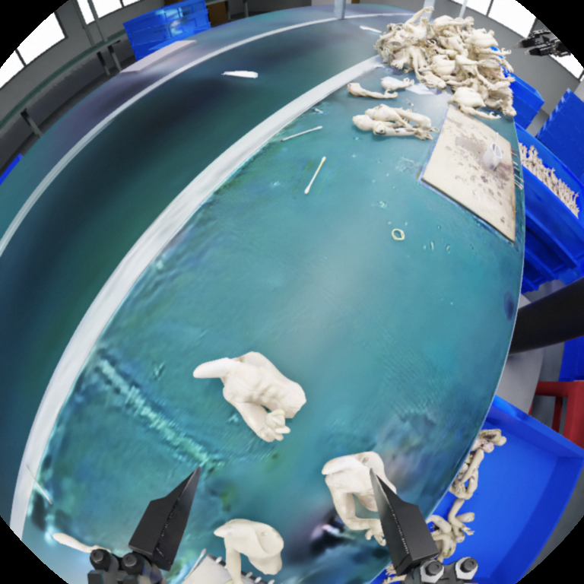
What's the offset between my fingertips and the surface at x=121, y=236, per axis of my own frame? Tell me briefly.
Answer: Move 21.4 centimeters left, 13.9 centimeters up and 18.1 centimeters forward.
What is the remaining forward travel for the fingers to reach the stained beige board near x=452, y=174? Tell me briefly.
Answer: Estimated 20.7 centimeters.
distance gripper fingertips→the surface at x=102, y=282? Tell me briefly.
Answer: 28.4 centimeters in a straight line.
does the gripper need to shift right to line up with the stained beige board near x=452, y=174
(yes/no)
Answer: Yes
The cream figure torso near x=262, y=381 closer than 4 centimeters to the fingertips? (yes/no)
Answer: No
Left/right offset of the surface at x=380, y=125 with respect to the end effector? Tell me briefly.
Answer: Just about 12.7 centimeters right.
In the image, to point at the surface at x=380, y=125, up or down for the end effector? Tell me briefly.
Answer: That's a move up.
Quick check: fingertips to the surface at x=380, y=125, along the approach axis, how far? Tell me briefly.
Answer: Still 22.1 centimeters.
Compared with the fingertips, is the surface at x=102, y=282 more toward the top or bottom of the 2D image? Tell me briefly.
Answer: The surface at x=102, y=282 is closer to the top edge than the fingertips.
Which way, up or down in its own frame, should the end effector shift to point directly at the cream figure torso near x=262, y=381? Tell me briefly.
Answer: Go up.
